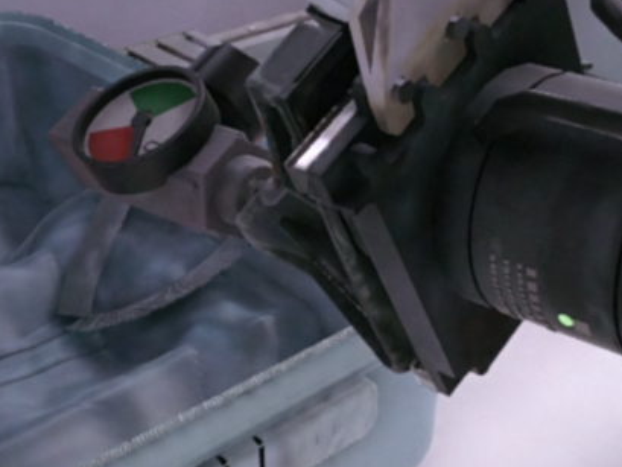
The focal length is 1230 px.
Question: How far does the camera sit from point (9, 218)? Report lengths in metres. Format: JSON
Answer: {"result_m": 0.788}

Question: How far does the camera sit from point (496, 438)? Report lengths in metres. Format: JSON
Answer: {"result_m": 0.617}

Question: How far does the camera sit from point (352, 379)? Report lengths in metres. Format: JSON
Answer: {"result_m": 0.499}

